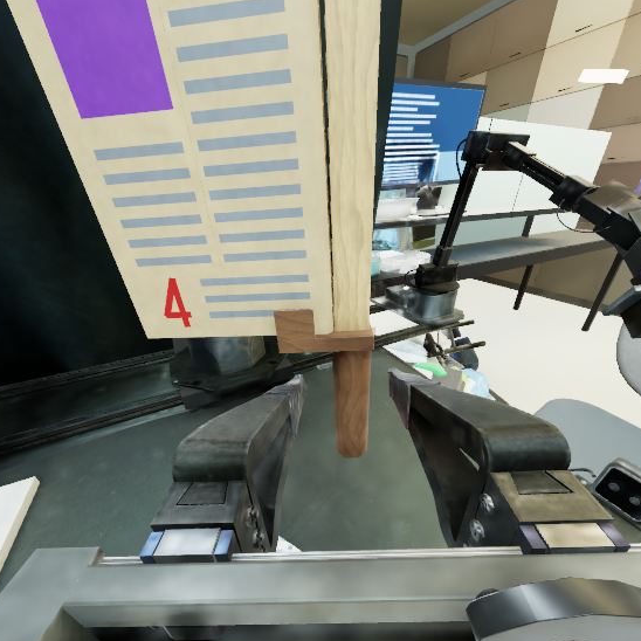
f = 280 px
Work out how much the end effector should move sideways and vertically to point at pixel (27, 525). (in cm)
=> The offset is 33.4 centimeters to the left and 22.9 centimeters down.
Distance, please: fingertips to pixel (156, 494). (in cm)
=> Roughly 32.0 centimeters.
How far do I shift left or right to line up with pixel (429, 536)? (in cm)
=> 9.7 centimeters to the right, more or less.
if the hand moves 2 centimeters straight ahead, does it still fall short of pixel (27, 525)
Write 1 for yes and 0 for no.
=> 1
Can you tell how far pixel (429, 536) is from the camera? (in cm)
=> Close to 28.8 centimeters.
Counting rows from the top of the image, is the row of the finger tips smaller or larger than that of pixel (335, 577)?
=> The row number is smaller for the finger tips.
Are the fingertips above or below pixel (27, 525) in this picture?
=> In the picture, the fingertips are above pixel (27, 525).
